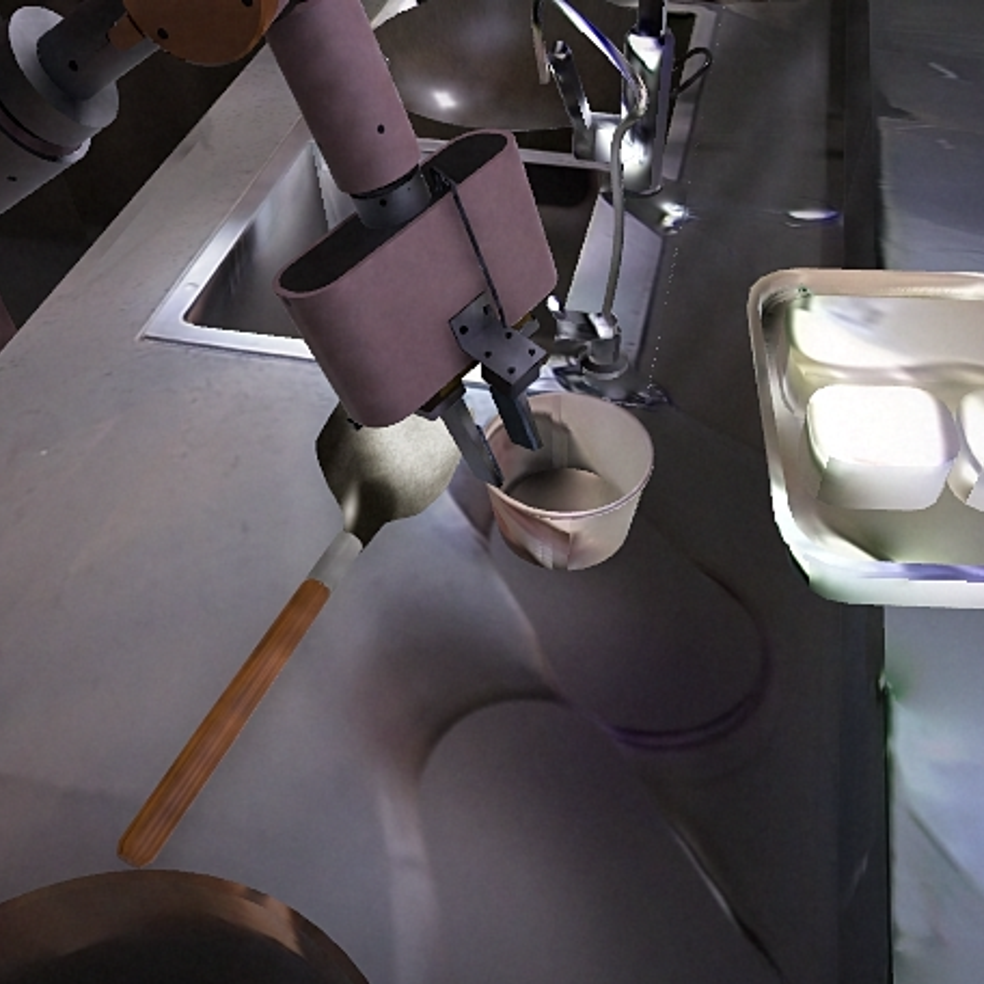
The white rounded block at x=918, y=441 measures 0.078 m across.
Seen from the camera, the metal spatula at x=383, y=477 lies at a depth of 0.691 m.
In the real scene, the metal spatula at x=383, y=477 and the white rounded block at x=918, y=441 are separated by 0.349 m, point to point.
